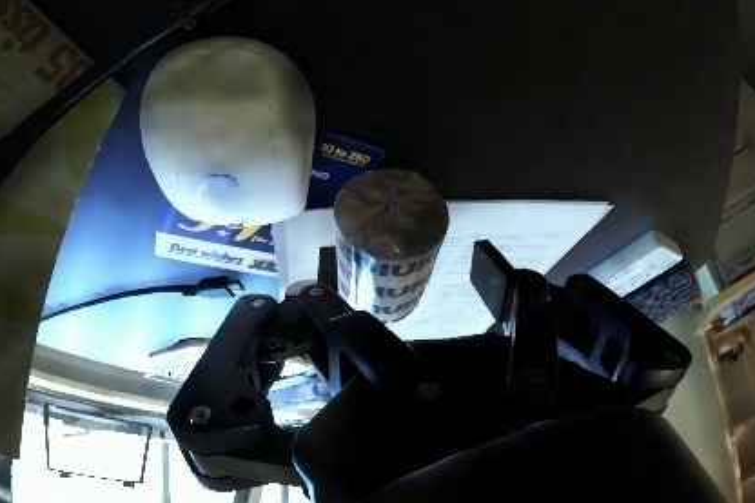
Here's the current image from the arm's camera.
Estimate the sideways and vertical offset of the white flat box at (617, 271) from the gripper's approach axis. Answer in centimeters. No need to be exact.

Right: 23 centimeters, down: 7 centimeters.

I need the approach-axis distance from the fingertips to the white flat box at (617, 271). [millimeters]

84 millimeters.

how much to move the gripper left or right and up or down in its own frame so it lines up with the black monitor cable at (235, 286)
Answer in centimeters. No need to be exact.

Left: 10 centimeters, down: 5 centimeters.

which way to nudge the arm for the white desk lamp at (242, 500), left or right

Left.

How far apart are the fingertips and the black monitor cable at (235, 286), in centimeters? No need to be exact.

13 centimeters.

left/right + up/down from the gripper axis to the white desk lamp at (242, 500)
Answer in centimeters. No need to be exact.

Left: 15 centimeters, down: 38 centimeters.

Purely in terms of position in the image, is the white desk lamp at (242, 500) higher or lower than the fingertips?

Lower.

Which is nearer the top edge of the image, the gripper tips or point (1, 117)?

Point (1, 117).

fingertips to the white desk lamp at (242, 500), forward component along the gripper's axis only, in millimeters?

74 millimeters.

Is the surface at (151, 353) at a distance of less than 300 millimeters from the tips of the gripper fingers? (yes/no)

No.

